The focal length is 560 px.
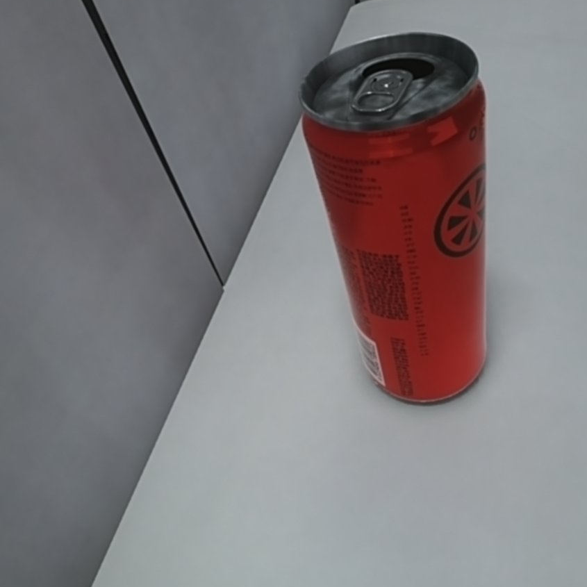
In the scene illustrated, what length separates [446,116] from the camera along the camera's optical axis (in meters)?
0.150

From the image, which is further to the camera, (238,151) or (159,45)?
(238,151)

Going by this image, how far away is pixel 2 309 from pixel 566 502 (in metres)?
0.214

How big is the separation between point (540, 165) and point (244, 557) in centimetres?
27.6

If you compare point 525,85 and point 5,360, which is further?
point 525,85

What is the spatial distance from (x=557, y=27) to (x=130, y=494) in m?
0.463

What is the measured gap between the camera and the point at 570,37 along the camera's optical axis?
430 millimetres

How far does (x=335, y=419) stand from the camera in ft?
0.852

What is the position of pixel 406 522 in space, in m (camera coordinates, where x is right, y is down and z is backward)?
(0.045, 0.089, -0.222)

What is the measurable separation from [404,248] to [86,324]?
13.0cm

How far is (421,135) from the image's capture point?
0.493ft

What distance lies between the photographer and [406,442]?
24.4cm

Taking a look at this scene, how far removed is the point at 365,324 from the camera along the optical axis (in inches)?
8.76

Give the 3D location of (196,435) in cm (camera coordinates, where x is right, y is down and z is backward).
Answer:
(-4.6, 6.8, -27.2)

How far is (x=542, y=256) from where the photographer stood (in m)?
0.292

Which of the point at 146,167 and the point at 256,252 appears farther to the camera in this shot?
the point at 256,252

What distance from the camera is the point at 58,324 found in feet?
0.696
